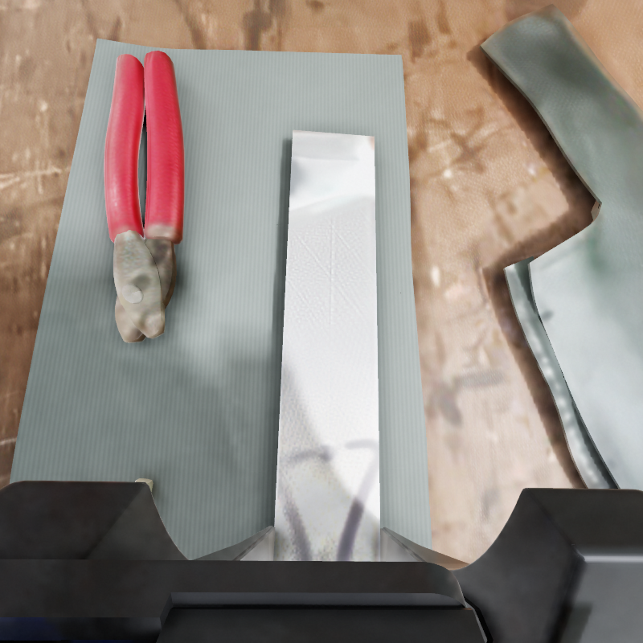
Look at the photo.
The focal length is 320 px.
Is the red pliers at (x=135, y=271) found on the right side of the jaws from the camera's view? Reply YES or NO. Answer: NO.
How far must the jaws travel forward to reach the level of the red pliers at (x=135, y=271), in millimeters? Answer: 51
